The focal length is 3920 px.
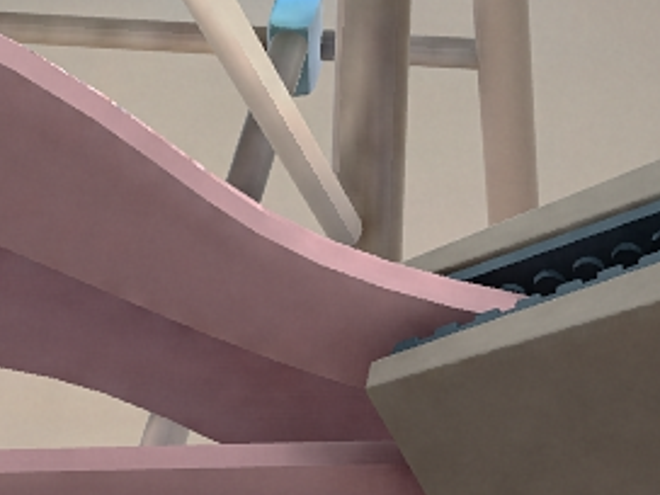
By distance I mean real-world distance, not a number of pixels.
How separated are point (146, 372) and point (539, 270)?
58 millimetres

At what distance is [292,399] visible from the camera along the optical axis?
40.8 cm

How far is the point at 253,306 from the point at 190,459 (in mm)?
21

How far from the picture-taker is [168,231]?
0.362 meters

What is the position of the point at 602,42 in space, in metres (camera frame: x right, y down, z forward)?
(0.137, -0.103, 1.967)

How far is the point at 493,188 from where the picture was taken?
1027mm

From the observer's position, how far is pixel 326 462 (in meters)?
0.376

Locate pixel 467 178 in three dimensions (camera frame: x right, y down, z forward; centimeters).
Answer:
(6.5, -3.3, 186.3)

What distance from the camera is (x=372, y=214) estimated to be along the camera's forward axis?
730mm

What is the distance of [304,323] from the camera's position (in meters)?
0.366

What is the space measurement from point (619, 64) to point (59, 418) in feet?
1.294

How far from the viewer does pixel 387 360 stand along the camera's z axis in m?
0.362

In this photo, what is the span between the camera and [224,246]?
362 mm

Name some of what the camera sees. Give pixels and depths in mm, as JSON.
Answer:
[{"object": "metal drying rack", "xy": [353, 212], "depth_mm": 717}, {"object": "pink hanger", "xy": [47, 166], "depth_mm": 360}]
